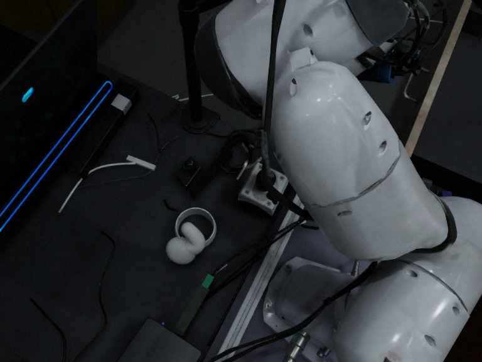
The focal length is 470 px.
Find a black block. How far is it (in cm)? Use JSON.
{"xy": [190, 172], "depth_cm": 95.0}
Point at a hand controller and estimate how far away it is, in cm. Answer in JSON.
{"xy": [189, 248], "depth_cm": 87.3}
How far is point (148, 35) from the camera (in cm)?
217.0
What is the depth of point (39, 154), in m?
0.890
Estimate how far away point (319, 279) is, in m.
0.787
